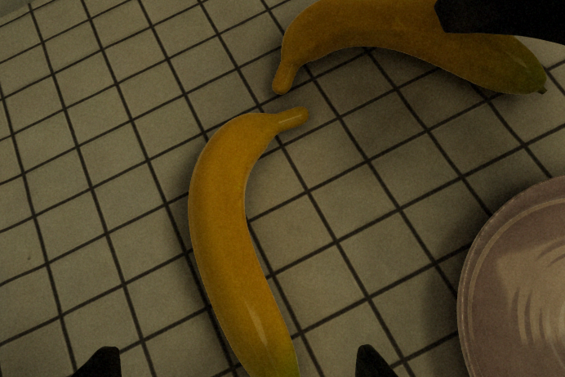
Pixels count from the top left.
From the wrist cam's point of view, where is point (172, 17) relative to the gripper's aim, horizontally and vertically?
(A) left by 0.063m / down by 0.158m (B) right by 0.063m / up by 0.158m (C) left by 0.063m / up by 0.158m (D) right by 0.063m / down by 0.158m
C
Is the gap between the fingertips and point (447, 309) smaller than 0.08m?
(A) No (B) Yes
A
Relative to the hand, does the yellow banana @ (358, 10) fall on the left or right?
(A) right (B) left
A
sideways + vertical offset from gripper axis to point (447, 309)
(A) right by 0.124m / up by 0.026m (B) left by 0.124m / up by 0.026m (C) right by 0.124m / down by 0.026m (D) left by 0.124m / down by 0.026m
C
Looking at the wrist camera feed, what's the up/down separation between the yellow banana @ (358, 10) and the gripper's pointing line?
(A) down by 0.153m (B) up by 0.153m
B
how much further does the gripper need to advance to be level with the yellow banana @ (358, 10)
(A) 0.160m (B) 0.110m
A
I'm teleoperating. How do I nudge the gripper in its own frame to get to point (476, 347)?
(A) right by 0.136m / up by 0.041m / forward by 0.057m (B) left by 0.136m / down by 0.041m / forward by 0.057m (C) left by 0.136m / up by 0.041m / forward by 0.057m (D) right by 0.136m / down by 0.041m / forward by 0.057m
D
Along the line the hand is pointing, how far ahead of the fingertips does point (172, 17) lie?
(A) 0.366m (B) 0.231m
B
